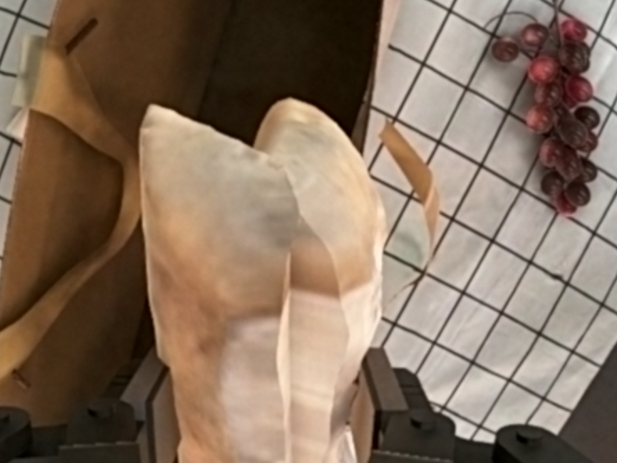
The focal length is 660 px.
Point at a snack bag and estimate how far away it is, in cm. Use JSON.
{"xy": [236, 236], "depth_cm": 11.3}
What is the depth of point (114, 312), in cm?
43.9
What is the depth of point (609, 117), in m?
0.48
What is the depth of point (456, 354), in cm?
53.9
